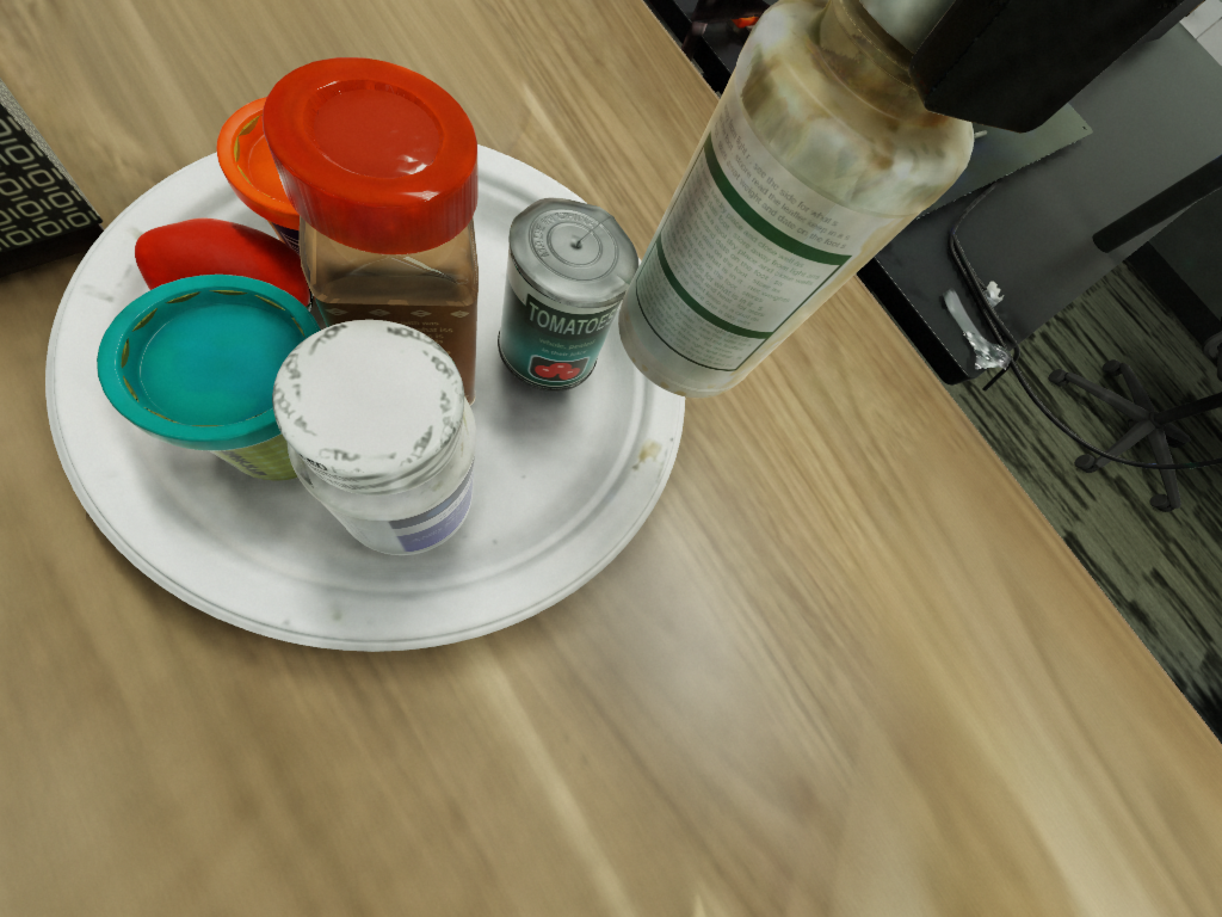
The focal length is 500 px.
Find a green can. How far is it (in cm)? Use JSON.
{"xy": [554, 239], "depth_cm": 16.4}
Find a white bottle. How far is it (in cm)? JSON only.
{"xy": [812, 123], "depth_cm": 7.2}
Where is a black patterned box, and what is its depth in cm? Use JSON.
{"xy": [78, 238], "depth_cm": 18.0}
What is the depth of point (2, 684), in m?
0.141
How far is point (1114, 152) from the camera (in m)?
0.676
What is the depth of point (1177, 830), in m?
0.230
